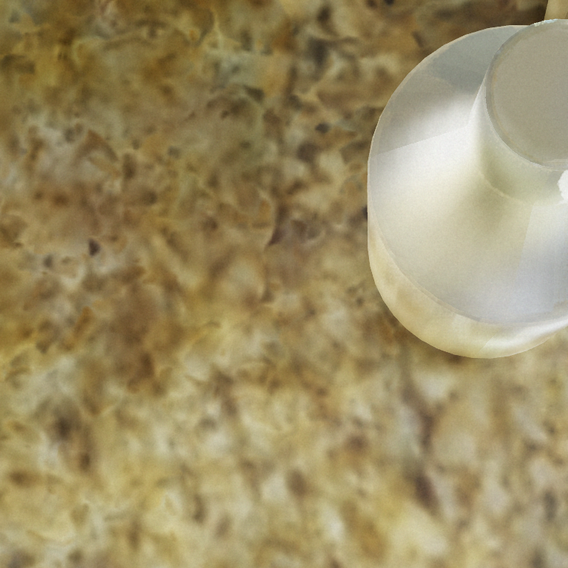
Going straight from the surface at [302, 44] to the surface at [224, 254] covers 7.5 centimeters.
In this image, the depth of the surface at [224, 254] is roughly 68.3 centimeters.
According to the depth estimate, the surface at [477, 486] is 67.3 centimeters from the camera.
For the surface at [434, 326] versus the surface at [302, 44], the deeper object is the surface at [302, 44].
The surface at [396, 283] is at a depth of 56.5 centimeters.
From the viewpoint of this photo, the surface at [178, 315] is 68.2 centimeters away.
